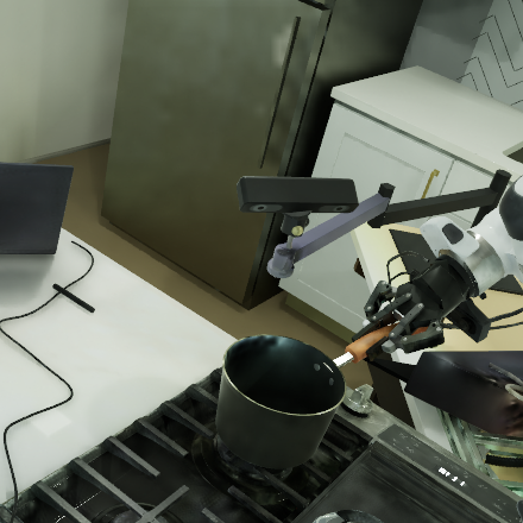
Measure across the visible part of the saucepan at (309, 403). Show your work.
Actual span ~ 15.9 cm
Opposite edges: (304, 342), (314, 454)
Span in the image = sqrt((314 - 304)**2 + (454 - 342)**2) = 112 px
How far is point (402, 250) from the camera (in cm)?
212.5
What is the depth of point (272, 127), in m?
2.594
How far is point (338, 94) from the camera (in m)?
2.538
